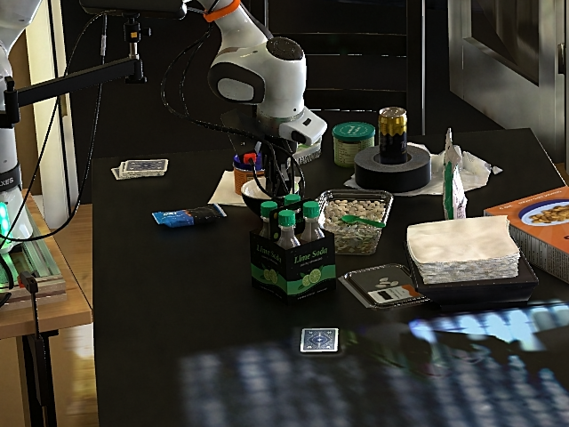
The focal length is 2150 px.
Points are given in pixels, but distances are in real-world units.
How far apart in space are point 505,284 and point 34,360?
0.844 metres

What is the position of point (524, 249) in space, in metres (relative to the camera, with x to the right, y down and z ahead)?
(0.447, 0.067, 4.003)

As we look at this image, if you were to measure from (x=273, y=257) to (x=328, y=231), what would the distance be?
0.367 feet

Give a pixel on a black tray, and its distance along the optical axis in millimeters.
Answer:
[463,300], 3822 millimeters

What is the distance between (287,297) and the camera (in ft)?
12.666

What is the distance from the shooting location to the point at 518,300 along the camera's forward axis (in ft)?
12.551

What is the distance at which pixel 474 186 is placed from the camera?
14.252 ft

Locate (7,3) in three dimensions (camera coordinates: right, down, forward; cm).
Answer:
(-48.9, -37.1, 379.7)

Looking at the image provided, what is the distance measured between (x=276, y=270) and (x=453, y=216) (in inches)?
14.51

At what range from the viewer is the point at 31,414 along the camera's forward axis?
4.126 metres

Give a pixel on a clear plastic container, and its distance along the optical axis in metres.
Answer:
(353, 241), 4.046 metres

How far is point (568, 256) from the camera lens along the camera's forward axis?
3.890m

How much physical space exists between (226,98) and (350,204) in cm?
35.6

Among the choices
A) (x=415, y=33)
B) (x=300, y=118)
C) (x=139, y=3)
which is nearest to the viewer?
(x=139, y=3)

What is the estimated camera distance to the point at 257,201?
417.1cm

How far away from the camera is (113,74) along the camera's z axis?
11.336ft

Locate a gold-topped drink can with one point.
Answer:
(388,139)

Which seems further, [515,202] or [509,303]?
[515,202]

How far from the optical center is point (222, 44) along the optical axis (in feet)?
13.236
